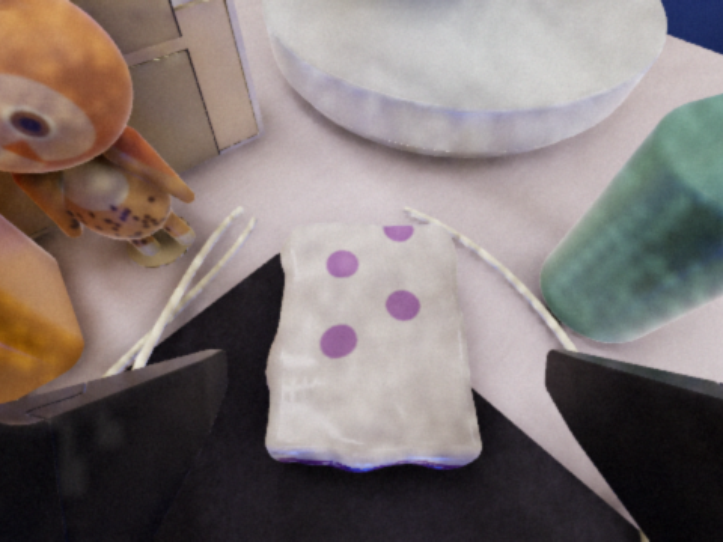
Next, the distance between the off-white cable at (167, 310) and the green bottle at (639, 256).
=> About 142 millimeters.
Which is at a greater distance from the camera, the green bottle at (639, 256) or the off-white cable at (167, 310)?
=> I'd go with the off-white cable.
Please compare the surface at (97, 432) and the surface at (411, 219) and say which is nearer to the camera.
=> The surface at (97, 432).
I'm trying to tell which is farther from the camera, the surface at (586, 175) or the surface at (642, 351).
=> The surface at (586, 175) is more distant.
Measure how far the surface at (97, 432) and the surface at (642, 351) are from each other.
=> Roughly 160 millimeters in a straight line.
